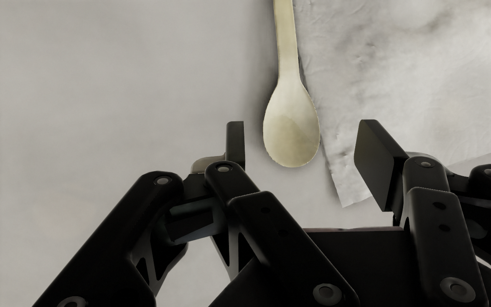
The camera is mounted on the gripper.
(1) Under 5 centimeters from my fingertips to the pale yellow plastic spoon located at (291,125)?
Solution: Nope.
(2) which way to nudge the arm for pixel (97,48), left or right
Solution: Left.
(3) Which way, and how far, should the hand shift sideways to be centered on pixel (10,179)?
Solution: 15.4 centimeters to the left.
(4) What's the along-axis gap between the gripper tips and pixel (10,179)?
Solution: 4.2 centimeters.
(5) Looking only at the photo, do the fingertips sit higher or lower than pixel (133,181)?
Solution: Higher.
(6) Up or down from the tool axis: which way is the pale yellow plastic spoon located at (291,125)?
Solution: Down.
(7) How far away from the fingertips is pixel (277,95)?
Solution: 6.7 centimeters.
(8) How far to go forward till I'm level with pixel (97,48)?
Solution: 7.6 centimeters.
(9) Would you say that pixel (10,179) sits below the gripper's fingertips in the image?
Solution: Yep.
